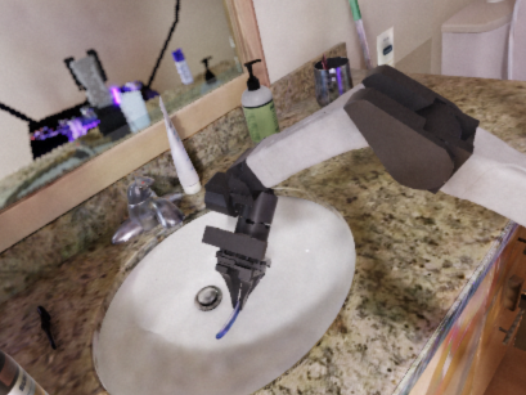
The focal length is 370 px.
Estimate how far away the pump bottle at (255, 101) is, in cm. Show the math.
True size ≈ 6.5 cm
Opposite edges: (242, 105), (272, 97)
Size in the image = √((272 - 242)² + (105 - 97)²) = 31 px
Distance = focal length · true size / size in the image = 370 · 6.5 / 31 = 77.6 cm
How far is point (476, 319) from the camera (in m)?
0.689
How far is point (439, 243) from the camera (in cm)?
50.0
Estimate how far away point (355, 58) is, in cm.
111.9
